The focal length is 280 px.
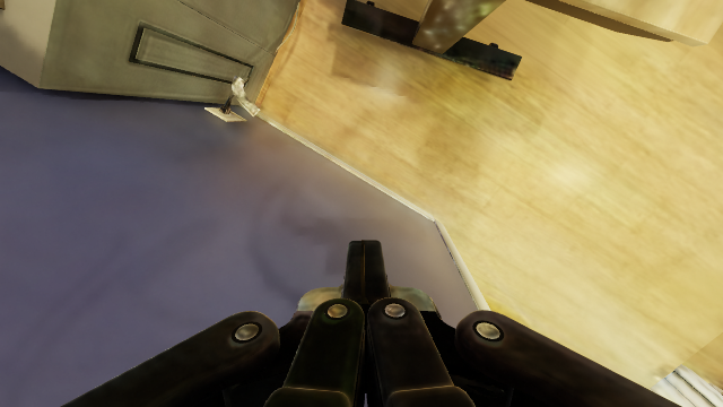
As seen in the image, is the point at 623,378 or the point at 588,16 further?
the point at 588,16

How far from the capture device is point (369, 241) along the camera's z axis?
0.10 meters

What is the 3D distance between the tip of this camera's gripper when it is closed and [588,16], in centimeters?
55.3

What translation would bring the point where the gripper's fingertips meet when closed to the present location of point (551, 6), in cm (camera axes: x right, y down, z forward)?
(28.9, -32.3, 31.7)

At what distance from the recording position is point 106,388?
44 millimetres

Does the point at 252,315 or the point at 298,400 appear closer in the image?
the point at 298,400

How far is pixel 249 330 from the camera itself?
5.6 cm

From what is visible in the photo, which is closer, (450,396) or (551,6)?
(450,396)

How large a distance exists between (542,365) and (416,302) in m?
0.03

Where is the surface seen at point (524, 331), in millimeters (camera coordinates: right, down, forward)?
(33, 26, 56)

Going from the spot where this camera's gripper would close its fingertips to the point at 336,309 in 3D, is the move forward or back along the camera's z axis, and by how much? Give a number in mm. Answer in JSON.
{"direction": "back", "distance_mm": 47}

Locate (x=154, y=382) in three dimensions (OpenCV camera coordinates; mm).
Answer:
(-34, 29, 45)

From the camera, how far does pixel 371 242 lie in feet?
0.33

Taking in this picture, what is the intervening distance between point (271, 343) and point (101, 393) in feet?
0.08

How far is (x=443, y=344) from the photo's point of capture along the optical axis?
60mm

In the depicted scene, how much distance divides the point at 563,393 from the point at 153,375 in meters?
0.07

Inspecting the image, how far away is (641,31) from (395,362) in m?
0.62

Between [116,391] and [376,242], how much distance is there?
2.88 inches

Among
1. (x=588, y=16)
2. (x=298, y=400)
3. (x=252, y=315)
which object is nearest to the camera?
(x=298, y=400)

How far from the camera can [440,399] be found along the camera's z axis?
0.04m

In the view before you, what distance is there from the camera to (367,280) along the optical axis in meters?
0.08

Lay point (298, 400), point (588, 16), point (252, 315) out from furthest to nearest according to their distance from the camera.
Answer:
point (588, 16) > point (252, 315) > point (298, 400)

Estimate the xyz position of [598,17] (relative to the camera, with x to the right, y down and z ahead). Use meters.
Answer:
(0.352, -0.276, 0.415)

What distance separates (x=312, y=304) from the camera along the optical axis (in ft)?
0.24

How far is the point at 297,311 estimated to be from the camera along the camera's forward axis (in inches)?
2.75

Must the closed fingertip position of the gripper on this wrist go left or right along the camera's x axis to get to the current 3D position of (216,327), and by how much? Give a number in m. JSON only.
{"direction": "left", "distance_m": 0.031}
